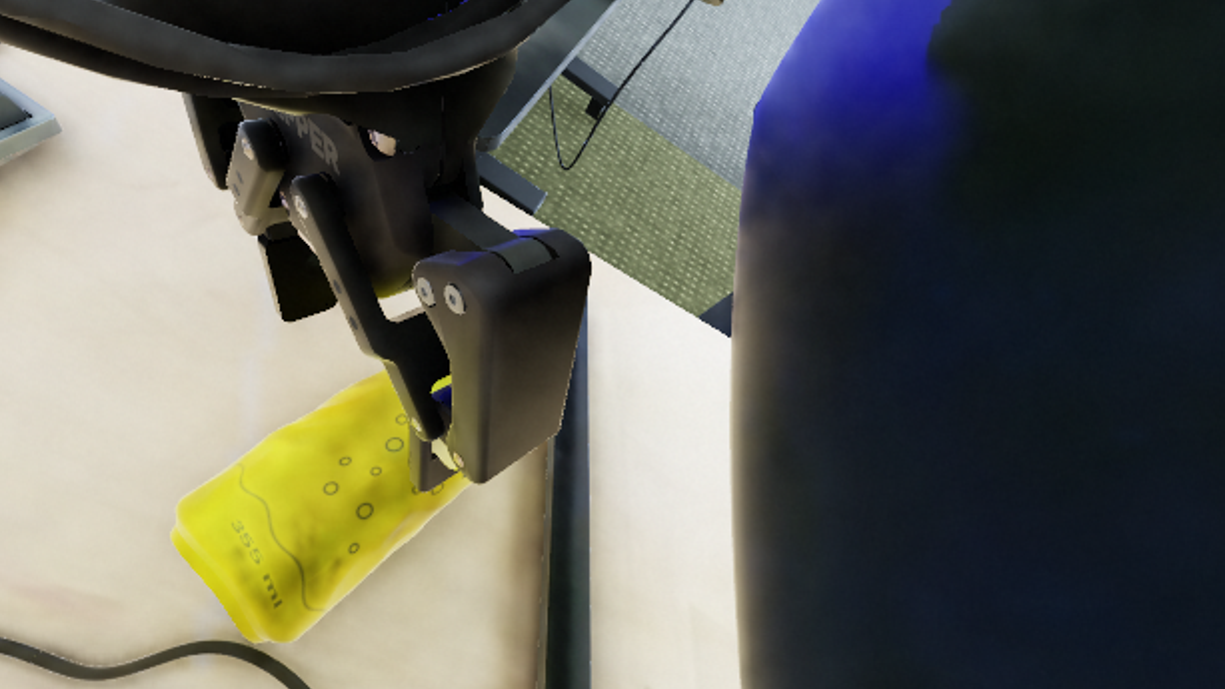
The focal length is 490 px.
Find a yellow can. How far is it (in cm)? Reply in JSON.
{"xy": [292, 508], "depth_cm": 17.5}
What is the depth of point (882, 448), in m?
0.09
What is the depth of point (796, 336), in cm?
12.3
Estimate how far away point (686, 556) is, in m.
0.30
